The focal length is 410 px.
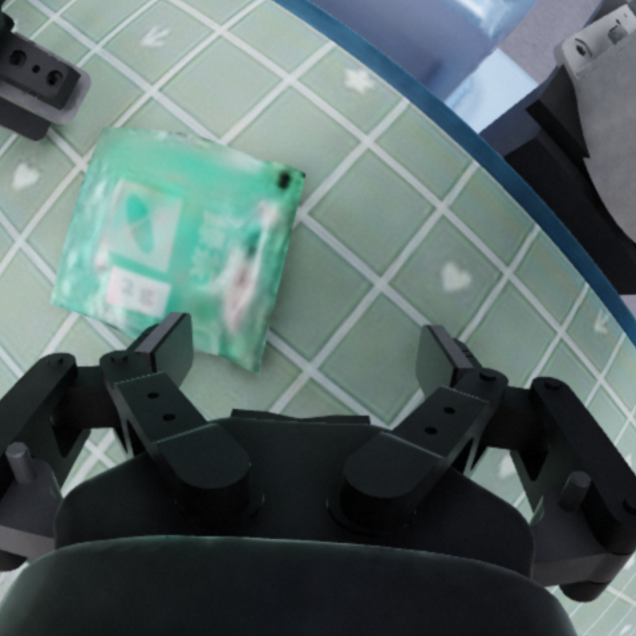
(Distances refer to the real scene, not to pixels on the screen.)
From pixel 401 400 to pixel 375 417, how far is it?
0.015 m

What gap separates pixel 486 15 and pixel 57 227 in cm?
33.8

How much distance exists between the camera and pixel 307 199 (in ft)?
0.584

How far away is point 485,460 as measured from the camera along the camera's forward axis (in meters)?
0.194

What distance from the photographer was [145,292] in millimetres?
166

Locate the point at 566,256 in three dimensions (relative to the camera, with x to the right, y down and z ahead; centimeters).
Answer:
(14.2, -3.2, 19.9)

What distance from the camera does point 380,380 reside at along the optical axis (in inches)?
7.28

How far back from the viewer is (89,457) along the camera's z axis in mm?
167

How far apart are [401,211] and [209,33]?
137 millimetres

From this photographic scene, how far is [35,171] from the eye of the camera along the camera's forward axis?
159 mm

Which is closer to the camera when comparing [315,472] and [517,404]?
[315,472]

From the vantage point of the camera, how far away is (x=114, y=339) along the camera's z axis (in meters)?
0.168

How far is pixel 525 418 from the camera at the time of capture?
0.098 meters

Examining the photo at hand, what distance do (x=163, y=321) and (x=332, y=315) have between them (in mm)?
77

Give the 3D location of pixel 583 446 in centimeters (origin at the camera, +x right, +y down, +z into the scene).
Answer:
(5.8, 3.0, 7.3)

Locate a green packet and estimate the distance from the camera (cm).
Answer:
[150,233], 16.3 cm

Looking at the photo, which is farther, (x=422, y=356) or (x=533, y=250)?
(x=533, y=250)

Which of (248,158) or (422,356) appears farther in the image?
(248,158)
